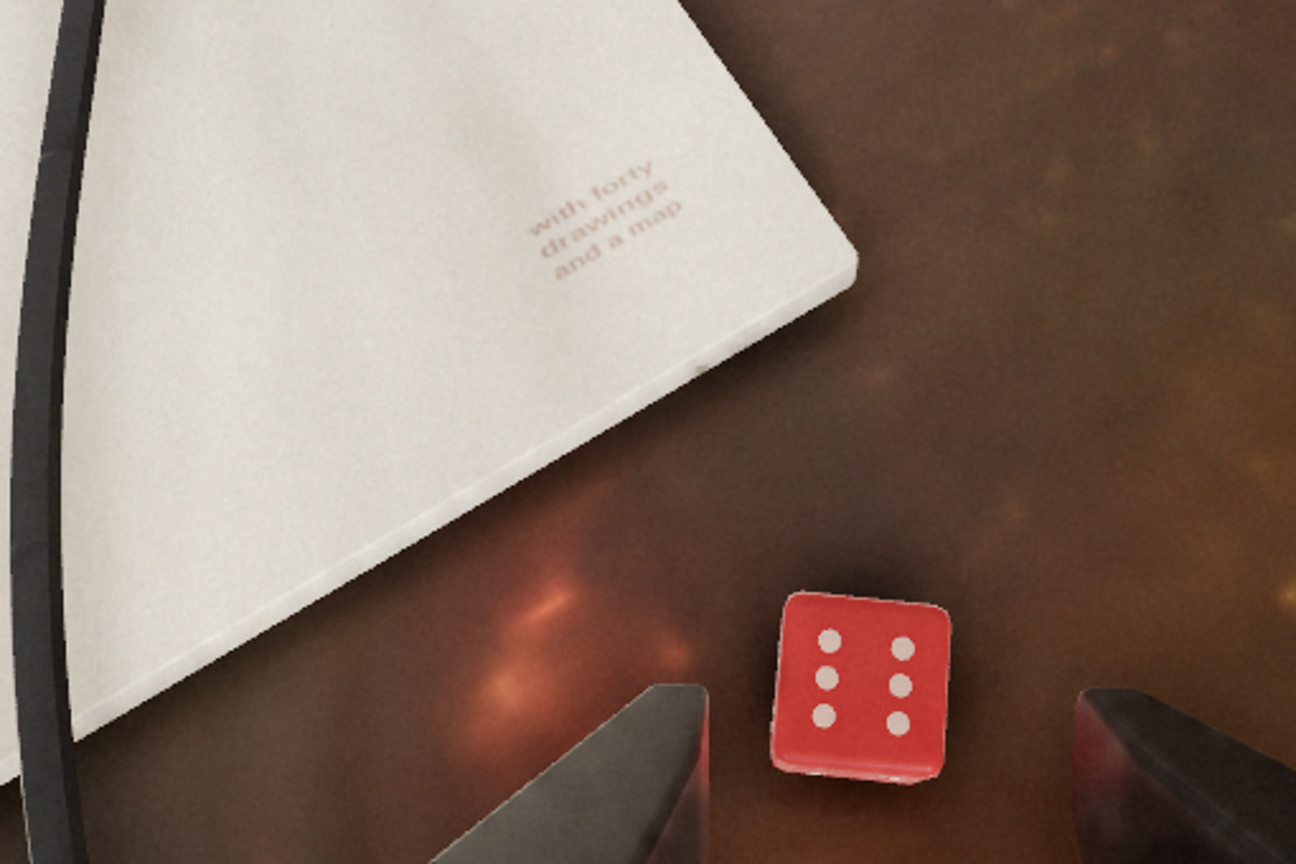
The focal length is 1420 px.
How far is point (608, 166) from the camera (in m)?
0.141
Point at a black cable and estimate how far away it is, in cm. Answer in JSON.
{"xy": [39, 453], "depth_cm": 11.0}
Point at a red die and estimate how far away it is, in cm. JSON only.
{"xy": [852, 705], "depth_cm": 11.6}
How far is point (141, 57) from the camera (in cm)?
14.7
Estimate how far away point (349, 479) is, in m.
0.131
